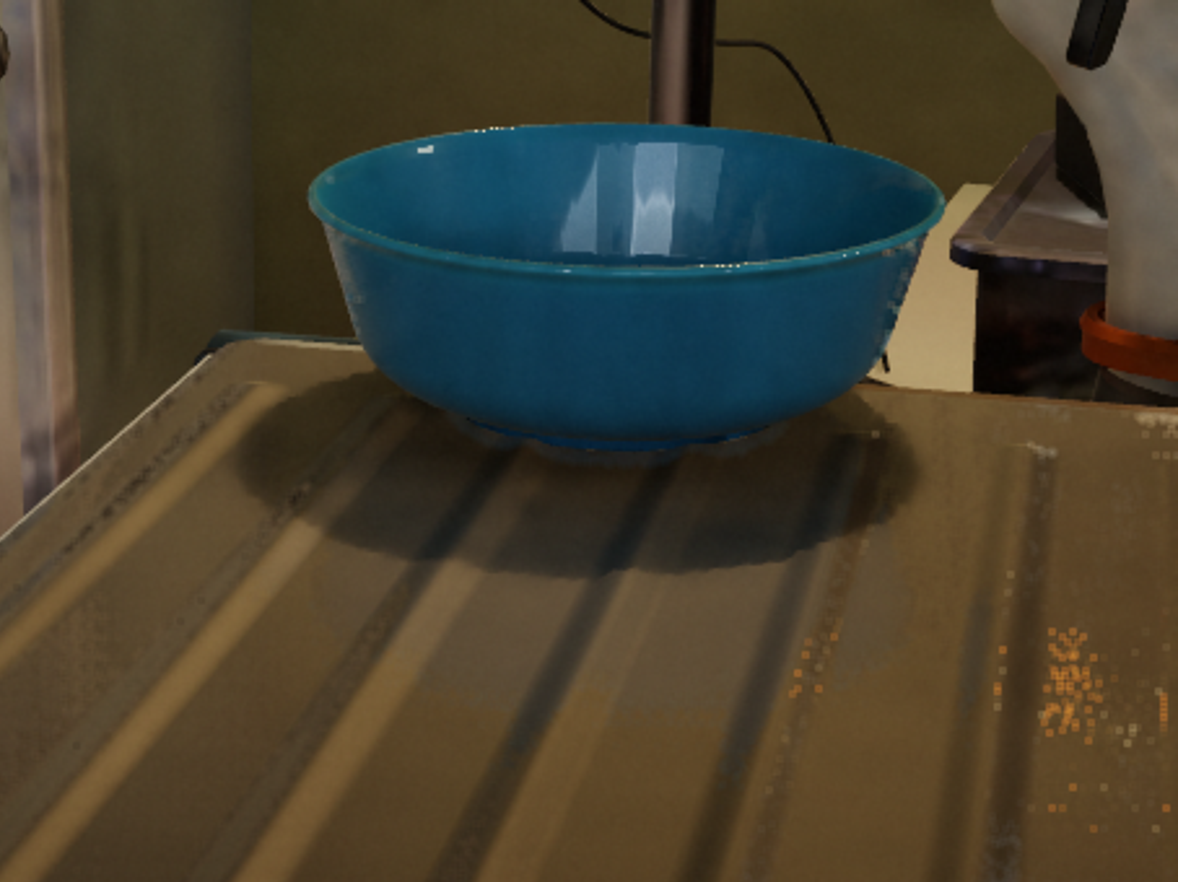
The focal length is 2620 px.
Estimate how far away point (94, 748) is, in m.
0.351
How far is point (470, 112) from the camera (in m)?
2.626
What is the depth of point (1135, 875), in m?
0.318
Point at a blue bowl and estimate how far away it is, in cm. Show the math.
Position in the image: (533, 304)
Edge pixels: (342, 286), (907, 286)
Apparent span = 907 - 342 = 565 px
True span ≈ 9.9 cm
Distance = focal length * true span / apparent span = 2620 * 9.9 / 565 = 45.9 cm
